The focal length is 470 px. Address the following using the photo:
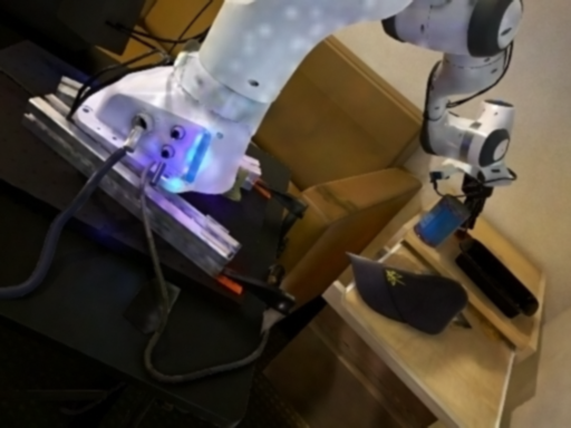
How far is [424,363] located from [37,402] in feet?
2.92

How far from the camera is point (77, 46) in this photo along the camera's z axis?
793 millimetres

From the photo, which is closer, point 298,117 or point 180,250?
point 180,250

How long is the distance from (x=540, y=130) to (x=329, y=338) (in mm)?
885

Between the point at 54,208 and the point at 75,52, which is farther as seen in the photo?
the point at 75,52

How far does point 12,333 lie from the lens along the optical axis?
1182 mm

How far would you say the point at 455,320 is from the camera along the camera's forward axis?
1.00m

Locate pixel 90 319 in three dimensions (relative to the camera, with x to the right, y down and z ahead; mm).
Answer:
(-198, 107, 476)

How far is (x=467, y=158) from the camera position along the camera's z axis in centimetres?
103.8

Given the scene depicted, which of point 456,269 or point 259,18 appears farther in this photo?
point 456,269

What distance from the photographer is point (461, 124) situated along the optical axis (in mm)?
1042

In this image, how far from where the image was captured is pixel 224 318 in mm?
579

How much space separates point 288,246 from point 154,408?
1.928ft

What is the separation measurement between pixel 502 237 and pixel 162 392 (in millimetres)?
1325

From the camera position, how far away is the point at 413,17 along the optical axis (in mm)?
726

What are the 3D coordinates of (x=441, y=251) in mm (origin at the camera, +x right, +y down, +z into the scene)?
(380, 91, 1146)

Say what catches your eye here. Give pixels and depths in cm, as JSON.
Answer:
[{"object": "dark blue cap", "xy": [427, 313], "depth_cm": 89.2}, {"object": "blue can", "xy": [443, 216], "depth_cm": 108.5}, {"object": "black plastic tray", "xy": [485, 269], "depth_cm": 120.0}]

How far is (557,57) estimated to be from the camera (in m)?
1.36
